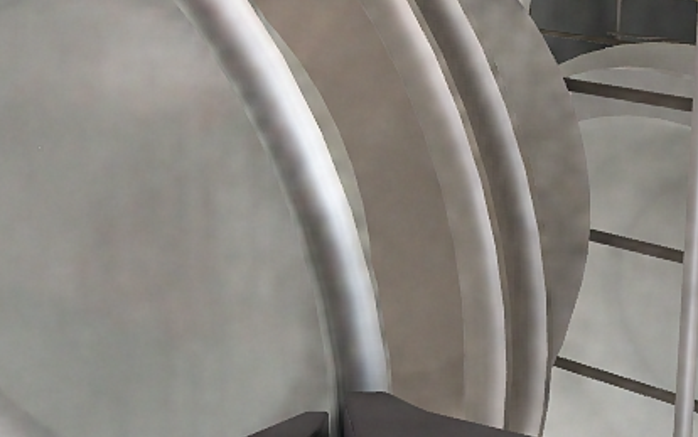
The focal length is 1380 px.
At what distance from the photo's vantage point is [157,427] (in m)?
0.22

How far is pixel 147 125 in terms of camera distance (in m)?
0.21

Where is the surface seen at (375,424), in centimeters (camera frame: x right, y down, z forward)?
(0.2, 1.6, 10.8)

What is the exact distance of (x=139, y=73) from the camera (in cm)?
20.8

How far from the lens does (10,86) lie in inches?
8.66

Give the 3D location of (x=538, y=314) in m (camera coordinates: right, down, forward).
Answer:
(0.025, 0.012, 0.179)

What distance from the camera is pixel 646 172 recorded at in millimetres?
456

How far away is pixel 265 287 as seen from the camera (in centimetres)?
20.8

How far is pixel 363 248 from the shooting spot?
0.14 meters

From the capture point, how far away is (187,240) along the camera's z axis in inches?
8.34

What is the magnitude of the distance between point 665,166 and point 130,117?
0.906 feet

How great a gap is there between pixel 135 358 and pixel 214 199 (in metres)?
0.03

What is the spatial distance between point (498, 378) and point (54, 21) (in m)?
0.09

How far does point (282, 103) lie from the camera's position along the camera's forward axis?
13.7 centimetres

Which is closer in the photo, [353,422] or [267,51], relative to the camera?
[353,422]

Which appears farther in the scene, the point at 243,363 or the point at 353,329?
the point at 243,363

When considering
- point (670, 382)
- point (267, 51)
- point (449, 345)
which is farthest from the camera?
point (670, 382)

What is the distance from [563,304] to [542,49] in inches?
1.60

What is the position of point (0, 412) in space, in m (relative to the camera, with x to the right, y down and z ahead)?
(-0.060, 0.033, 0.239)

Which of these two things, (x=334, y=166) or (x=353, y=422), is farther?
(x=334, y=166)

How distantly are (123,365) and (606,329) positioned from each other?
0.959 ft

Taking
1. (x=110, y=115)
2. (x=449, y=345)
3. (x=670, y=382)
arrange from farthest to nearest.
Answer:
(x=670, y=382) > (x=449, y=345) > (x=110, y=115)

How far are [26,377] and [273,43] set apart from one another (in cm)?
11.6
